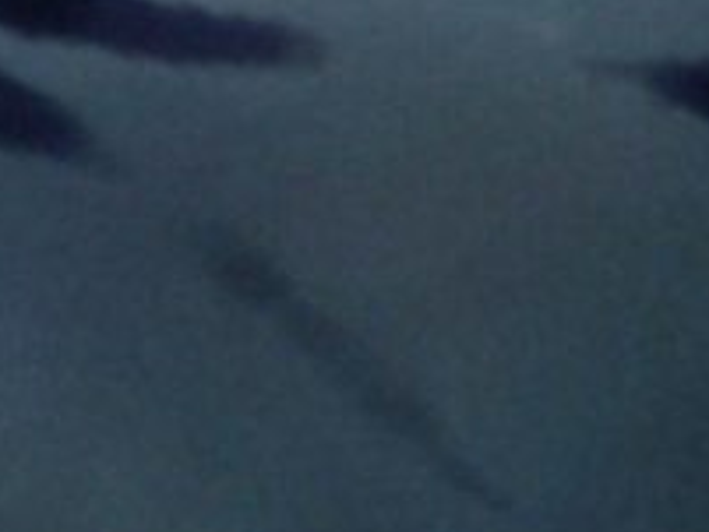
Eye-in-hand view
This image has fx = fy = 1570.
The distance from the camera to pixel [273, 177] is 5 in.
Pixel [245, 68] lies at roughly 5 in from the camera.
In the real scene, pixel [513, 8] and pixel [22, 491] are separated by 2 in, point to point.
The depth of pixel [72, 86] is 5 in.
